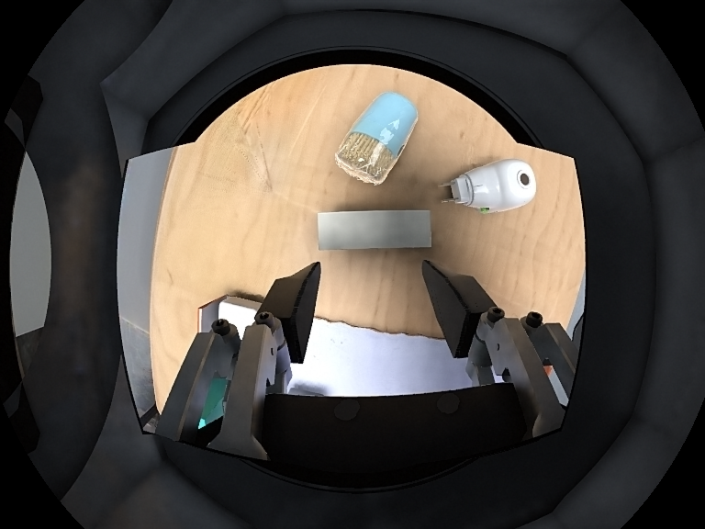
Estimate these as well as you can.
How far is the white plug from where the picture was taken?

0.158 meters

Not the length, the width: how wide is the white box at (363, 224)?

0.024 meters

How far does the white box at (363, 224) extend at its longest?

0.070 meters

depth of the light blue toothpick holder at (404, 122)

0.166 meters

